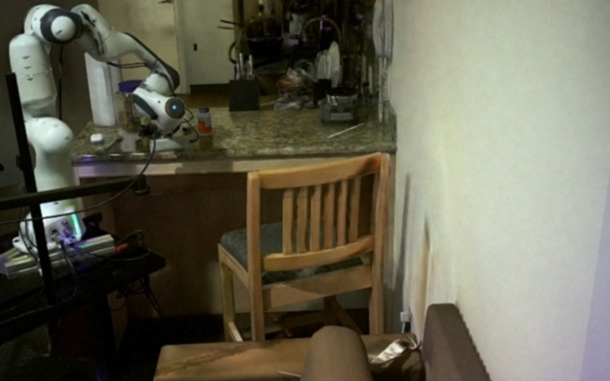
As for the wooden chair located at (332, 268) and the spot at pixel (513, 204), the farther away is the wooden chair located at (332, 268).
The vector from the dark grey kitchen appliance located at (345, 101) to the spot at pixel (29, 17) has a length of 1.20 m.
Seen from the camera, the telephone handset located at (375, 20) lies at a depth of 2.65 m.
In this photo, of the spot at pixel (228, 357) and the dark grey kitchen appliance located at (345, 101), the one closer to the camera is the spot at pixel (228, 357).
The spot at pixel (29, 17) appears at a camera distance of 2.14 m.
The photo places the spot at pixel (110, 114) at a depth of 2.92 m.
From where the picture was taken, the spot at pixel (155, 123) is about 2.46 m away.
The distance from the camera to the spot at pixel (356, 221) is 2.41 m.
